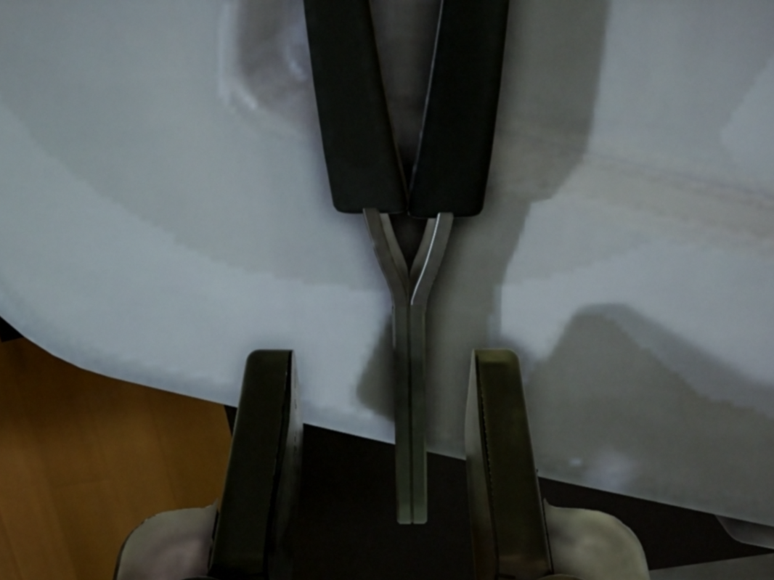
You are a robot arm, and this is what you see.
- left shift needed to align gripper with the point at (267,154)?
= yes
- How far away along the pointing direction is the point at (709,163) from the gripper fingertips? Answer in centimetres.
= 3.8
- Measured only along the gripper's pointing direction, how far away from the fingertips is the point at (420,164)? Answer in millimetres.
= 20
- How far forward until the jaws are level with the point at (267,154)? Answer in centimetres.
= 3.5
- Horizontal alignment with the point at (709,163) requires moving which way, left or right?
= right
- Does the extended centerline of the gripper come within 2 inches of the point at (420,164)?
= yes
